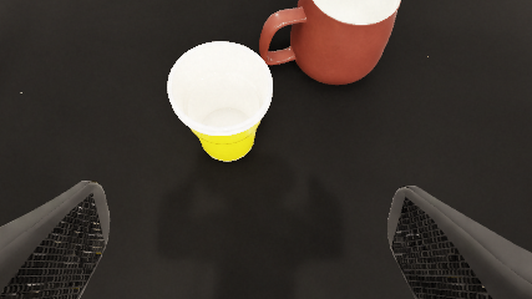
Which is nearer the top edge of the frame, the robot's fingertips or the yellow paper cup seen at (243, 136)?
the yellow paper cup seen at (243, 136)

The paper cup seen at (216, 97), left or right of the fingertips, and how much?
left: 3.6 cm

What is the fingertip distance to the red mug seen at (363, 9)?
30.6 cm

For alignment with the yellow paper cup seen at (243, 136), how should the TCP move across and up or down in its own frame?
left: 1.0 cm / down: 4.0 cm

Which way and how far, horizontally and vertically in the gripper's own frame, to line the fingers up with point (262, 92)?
right: 0.4 cm / down: 1.3 cm

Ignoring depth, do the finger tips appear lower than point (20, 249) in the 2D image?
no

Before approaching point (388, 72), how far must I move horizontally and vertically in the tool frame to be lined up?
right: 13.8 cm / down: 2.2 cm

